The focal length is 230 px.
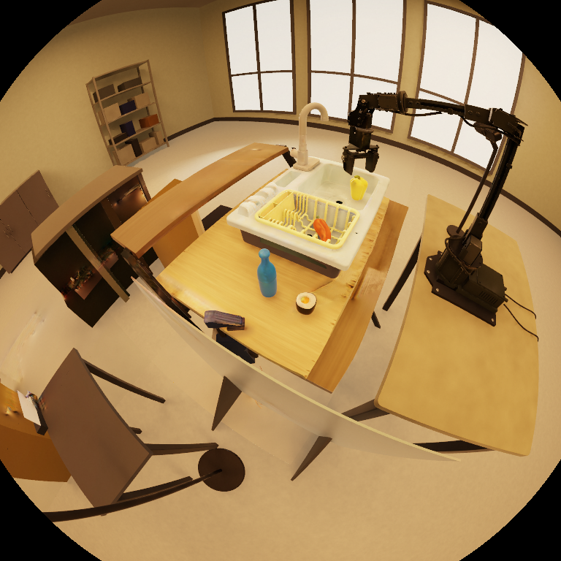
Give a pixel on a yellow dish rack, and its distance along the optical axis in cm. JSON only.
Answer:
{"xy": [285, 209], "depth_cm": 46.6}

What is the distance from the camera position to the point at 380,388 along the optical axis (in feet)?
1.114

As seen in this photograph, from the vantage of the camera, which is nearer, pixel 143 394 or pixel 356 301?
pixel 356 301

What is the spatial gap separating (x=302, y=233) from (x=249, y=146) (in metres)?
0.544

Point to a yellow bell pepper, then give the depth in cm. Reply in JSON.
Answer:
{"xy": [355, 182], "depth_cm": 52.4}

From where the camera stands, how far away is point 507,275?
0.456 m

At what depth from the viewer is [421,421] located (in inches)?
11.14

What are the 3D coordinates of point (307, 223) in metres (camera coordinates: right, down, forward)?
(0.061, -0.128, 0.507)

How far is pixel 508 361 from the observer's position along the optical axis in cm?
31.1

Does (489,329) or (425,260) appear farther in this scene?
(425,260)

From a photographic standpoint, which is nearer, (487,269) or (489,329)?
(489,329)

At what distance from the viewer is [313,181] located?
0.577 m

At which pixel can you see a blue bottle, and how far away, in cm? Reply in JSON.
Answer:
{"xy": [267, 283], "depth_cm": 38.5}

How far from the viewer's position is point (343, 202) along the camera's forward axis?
57.3cm

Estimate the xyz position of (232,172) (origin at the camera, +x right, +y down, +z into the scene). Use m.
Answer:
(-0.136, -0.309, 0.594)

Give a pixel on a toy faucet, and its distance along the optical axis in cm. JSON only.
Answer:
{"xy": [302, 162], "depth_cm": 56.2}

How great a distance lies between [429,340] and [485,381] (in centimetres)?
16.9

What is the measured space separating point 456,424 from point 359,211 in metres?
0.465

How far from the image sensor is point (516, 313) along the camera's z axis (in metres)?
0.379

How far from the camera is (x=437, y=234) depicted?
0.563 metres

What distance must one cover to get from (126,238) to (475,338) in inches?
32.07
